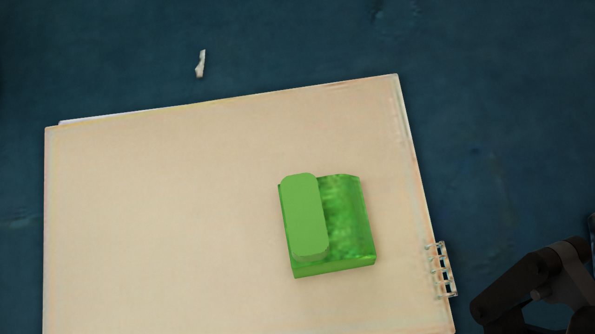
* **dist the point at x=138, y=112 to the green toy block @ x=311, y=231:** 196 mm.
* **the point at x=249, y=206 → the point at x=122, y=143 length:** 120 mm.
* **the point at x=178, y=176 ↔ the point at x=400, y=103 distance:** 190 mm.
* **z offset the point at x=122, y=143 from the green toy block @ x=311, y=231:** 93 mm.
* **the point at x=138, y=112 distance from viewpoint:** 503 mm.
* **the point at x=178, y=176 distance from lens:** 480 mm.
